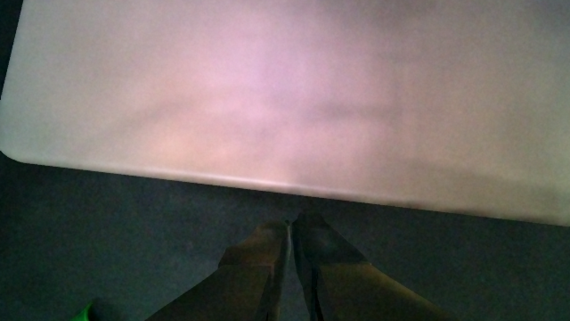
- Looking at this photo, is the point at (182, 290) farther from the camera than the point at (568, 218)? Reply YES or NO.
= YES
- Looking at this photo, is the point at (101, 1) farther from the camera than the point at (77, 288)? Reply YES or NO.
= NO
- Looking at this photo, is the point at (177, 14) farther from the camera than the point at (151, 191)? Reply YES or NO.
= NO
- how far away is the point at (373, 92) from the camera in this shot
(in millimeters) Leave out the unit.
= 63
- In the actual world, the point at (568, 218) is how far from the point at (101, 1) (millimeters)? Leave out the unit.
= 112
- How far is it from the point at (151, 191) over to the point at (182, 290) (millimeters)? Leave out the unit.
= 59
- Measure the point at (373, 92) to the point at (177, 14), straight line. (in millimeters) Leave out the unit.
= 47
